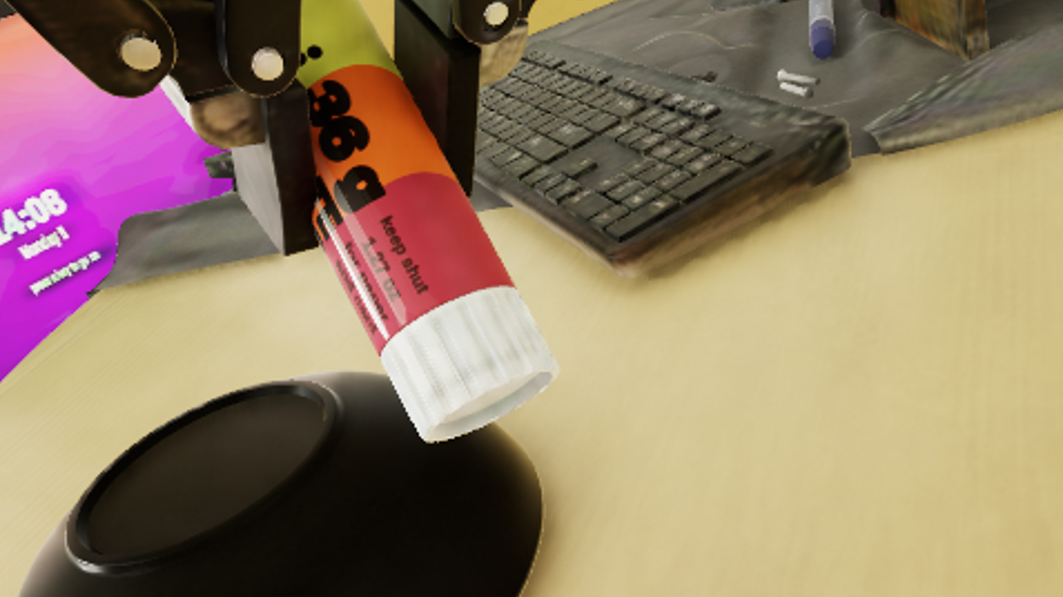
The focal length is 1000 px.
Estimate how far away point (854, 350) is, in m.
0.387
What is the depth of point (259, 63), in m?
0.155
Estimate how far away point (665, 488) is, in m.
0.353
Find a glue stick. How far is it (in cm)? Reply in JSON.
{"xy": [395, 179], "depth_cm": 18.2}
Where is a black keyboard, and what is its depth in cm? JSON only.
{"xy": [560, 145], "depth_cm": 61.0}
